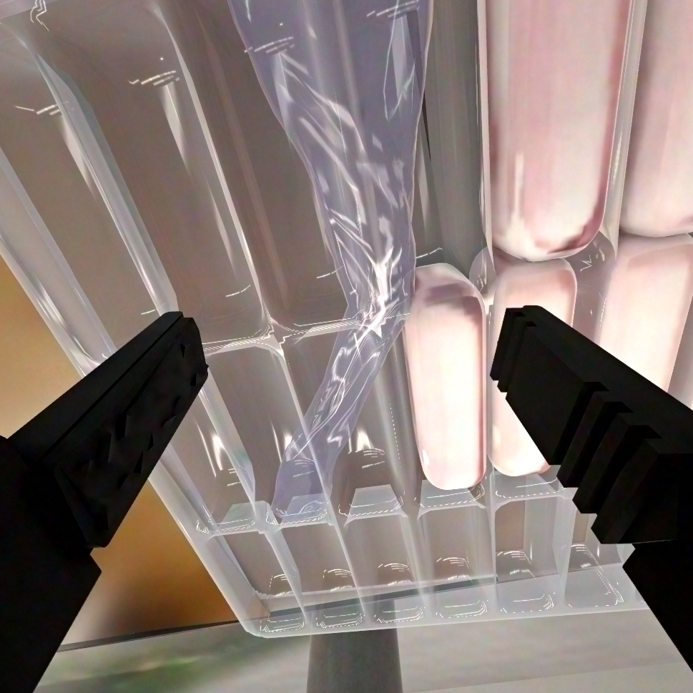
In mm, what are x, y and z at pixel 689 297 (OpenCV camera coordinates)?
(120, -17, 118)

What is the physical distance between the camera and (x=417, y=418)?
6.02 inches

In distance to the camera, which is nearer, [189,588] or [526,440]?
[526,440]

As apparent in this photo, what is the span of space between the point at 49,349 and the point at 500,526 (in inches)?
11.43

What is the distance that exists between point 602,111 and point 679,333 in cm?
8.5

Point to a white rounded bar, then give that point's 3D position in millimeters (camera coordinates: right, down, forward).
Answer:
[443,398], at (40, 21, 138)

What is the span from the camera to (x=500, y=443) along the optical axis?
0.152 metres

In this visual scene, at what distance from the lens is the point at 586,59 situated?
87mm

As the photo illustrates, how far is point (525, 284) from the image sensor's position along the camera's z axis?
0.382 ft

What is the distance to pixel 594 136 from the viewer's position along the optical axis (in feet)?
0.313

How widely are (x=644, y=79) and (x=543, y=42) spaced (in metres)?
0.037

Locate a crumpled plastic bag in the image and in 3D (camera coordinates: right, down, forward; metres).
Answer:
(357, 159), at (0.003, -0.055, 0.097)

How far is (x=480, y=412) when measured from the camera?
14.3 centimetres

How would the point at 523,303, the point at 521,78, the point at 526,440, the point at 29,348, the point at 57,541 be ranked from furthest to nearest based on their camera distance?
the point at 29,348 → the point at 526,440 → the point at 523,303 → the point at 521,78 → the point at 57,541

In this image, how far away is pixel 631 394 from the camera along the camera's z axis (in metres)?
0.042

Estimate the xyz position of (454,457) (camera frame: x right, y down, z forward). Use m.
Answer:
(0.049, 0.050, 0.152)

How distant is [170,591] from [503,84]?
1.235 feet

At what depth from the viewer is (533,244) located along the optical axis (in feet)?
0.364
